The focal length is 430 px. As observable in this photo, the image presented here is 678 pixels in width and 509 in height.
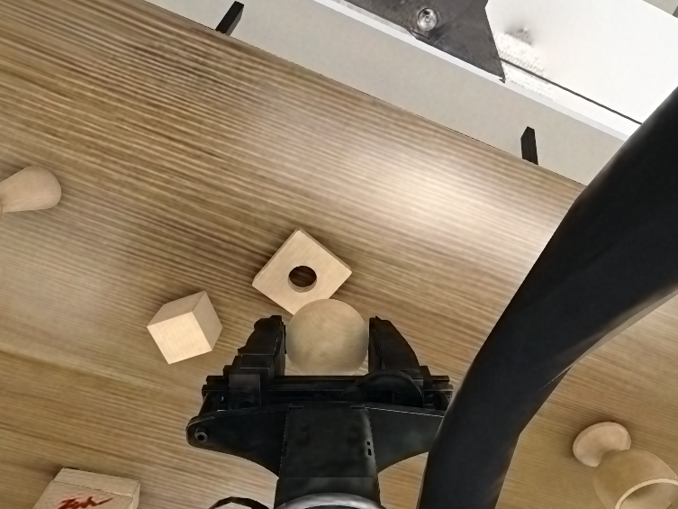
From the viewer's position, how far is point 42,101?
233 mm

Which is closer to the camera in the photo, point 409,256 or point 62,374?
point 409,256

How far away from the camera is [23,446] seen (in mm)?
311

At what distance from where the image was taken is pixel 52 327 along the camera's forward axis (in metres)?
0.278

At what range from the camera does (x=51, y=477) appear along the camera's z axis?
0.322m

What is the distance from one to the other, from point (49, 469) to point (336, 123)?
340mm

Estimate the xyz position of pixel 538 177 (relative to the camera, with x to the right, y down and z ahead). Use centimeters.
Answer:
(11.7, -4.4, 25.7)

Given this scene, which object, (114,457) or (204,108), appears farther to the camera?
(114,457)

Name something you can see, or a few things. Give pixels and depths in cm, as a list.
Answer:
- square wooden plate (329, 270): 26.2 cm
- wooden egg cup (661, 493): 28.6 cm
- flat wooden block (77, 479): 31.2 cm
- wooden ball (328, 324): 19.4 cm
- wooden cube (180, 319): 24.7 cm

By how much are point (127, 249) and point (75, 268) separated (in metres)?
0.038

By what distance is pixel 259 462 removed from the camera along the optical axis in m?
0.155

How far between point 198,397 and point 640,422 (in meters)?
0.330

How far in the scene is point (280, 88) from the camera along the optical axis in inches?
9.28

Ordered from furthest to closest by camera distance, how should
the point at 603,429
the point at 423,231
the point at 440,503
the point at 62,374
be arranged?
the point at 603,429 > the point at 62,374 > the point at 423,231 > the point at 440,503

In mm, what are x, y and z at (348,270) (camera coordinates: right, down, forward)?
(5, 10, 263)

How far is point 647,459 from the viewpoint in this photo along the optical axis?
279 millimetres

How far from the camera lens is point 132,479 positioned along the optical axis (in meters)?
0.324

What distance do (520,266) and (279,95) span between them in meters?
0.180
